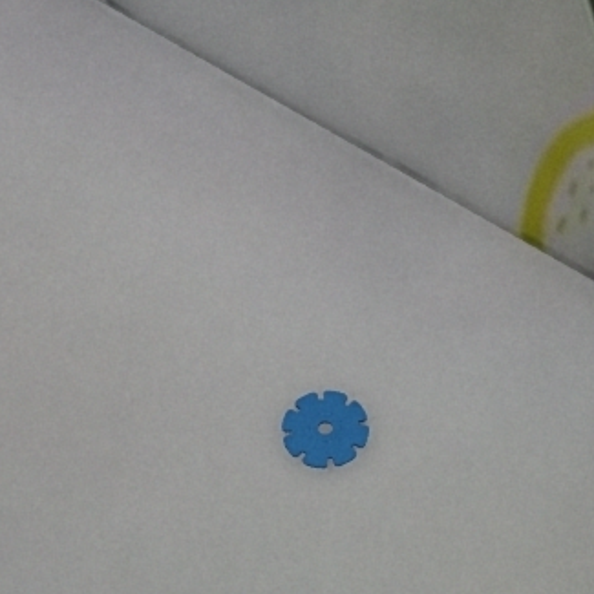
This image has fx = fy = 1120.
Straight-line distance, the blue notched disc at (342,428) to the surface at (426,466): 3.5 cm.
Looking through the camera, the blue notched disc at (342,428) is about 42.3 cm away.
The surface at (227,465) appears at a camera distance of 42.0 cm.
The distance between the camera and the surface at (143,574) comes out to 39.6 cm.
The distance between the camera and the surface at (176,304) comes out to 46.5 cm.
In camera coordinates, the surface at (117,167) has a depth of 51.2 cm.
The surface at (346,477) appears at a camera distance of 41.4 cm.
